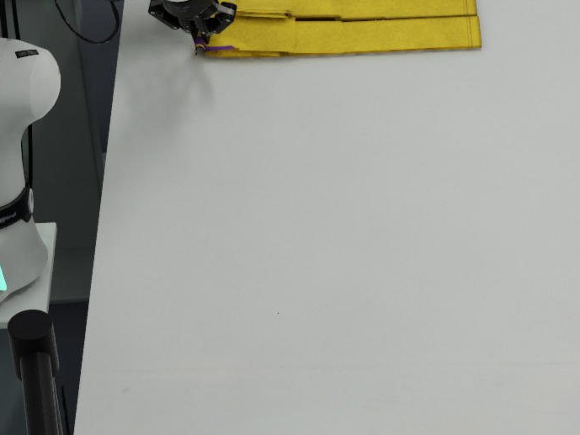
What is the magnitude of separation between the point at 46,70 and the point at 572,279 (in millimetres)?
752

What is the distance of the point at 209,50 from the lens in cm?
392.1

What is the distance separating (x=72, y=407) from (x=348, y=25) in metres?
0.907

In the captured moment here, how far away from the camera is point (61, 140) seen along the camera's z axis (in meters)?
4.571

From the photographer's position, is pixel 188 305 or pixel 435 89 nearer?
pixel 188 305

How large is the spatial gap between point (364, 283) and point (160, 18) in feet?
1.919

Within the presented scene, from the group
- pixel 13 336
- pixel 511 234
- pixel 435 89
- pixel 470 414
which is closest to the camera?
pixel 13 336

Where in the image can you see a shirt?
(401, 13)

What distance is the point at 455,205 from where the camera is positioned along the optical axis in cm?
363.4

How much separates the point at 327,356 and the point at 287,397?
0.090 metres

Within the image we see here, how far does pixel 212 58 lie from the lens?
392.0 cm

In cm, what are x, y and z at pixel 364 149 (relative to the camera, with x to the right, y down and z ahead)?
(10.5, -9.7, 373.9)

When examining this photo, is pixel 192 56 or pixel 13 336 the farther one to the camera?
pixel 192 56

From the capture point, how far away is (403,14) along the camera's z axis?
3962 millimetres

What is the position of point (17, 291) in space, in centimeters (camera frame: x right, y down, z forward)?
(-38.5, 10.5, 373.3)

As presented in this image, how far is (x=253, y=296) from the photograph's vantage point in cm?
351.5

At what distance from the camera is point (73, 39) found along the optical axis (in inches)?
174.42

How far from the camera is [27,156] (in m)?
4.592
